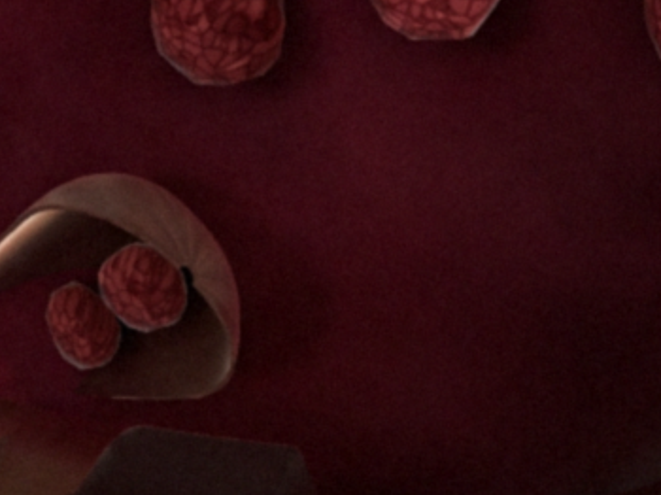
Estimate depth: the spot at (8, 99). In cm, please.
The depth is 16.5 centimetres.
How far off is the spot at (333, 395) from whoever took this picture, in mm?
197 millimetres or so.
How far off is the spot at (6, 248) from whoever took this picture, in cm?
Looks like 17.5 centimetres.
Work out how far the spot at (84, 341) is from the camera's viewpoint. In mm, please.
About 189 millimetres from the camera.
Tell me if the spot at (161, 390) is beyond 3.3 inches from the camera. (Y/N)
Y
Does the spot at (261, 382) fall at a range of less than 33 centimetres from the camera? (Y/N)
Y
